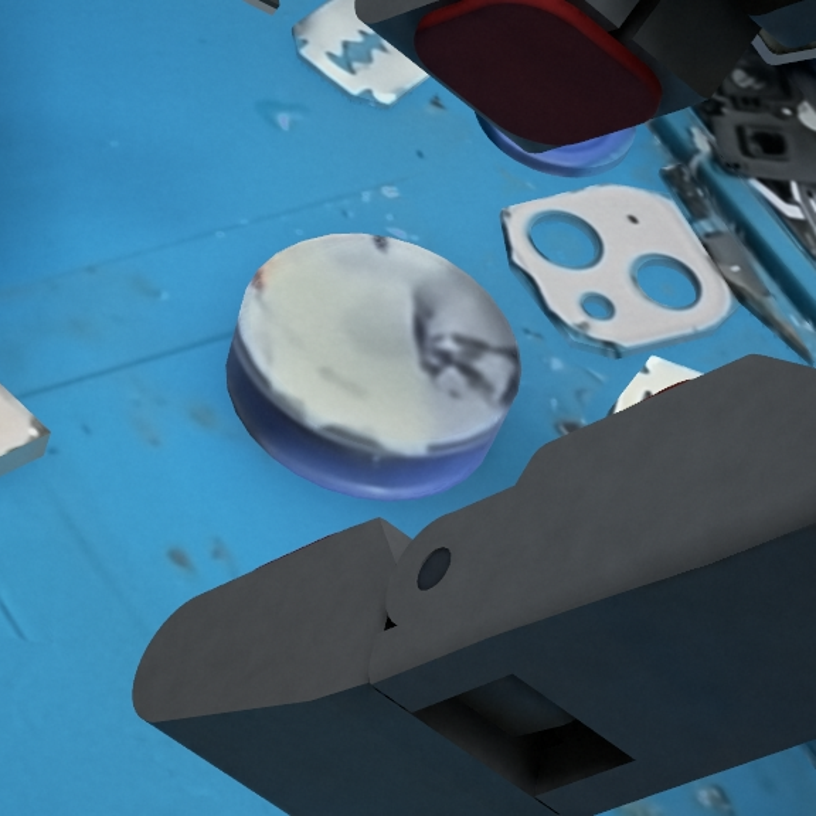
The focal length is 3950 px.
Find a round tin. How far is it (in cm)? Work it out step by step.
Position in the image: (350, 371)
Edge pixels: (242, 302), (498, 430)
Span in the image = sqrt((498 - 242)^2 + (430 - 302)^2) = 286 px
True span ≈ 4.6 cm
Distance from the camera = focal length * true span / span in the image = 3950 * 4.6 / 286 = 63.5 cm
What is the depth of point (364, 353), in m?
0.64
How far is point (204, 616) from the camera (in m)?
0.51
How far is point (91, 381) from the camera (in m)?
0.64
